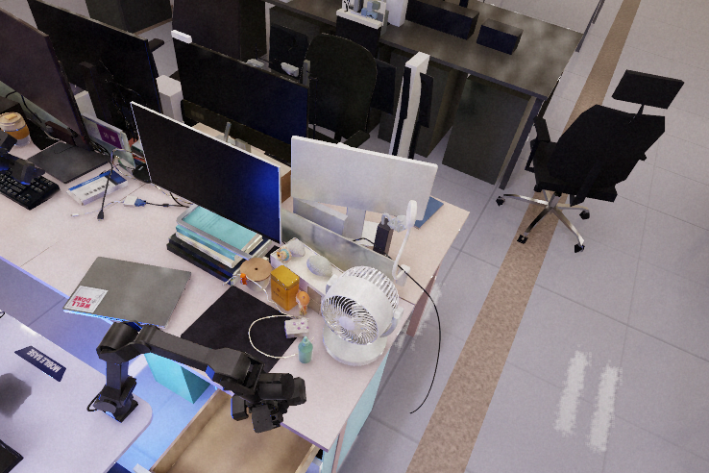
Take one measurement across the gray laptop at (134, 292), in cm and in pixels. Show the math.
Real size ~ 32.3 cm
Edge pixels: (79, 283), (179, 300)
Apparent size = sqrt((179 - 79)**2 + (300 - 283)**2) = 101 px
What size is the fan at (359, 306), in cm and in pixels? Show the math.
Real size ~ 30.1 cm
Edge pixels: (332, 357), (380, 271)
Apparent size = sqrt((380 - 332)**2 + (357 - 271)**2) = 98 px
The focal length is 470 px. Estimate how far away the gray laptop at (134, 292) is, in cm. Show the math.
Distance = focal length * real size / apparent size = 470 * 32.3 / 101 = 150.3 cm
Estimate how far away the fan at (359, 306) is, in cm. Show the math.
Distance = focal length * real size / apparent size = 470 * 30.1 / 98 = 144.4 cm
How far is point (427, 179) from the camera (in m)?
1.539
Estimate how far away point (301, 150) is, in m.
1.528
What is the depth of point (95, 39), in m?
1.708
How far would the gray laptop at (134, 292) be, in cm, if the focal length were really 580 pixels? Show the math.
Distance = focal length * real size / apparent size = 580 * 32.3 / 101 = 185.5 cm
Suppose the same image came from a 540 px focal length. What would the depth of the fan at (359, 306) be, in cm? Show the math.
Distance = focal length * real size / apparent size = 540 * 30.1 / 98 = 165.9 cm
